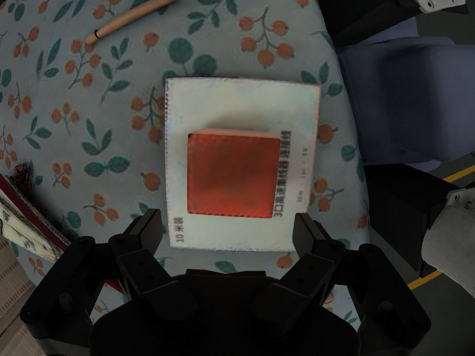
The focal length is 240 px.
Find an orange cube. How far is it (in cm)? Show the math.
Position in the image: (226, 186)
Edge pixels: (187, 170), (276, 175)
Size in the image = sqrt((276 - 187)^2 + (175 - 170)^2) = 89 px
True size: about 7.2 cm
Distance from the camera = focal length * true size / size in the image = 240 * 7.2 / 89 = 19.4 cm
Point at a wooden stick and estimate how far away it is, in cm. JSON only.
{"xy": [114, 23], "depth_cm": 23.5}
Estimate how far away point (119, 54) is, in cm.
26.2
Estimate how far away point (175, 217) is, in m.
0.273
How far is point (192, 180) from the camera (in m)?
0.191
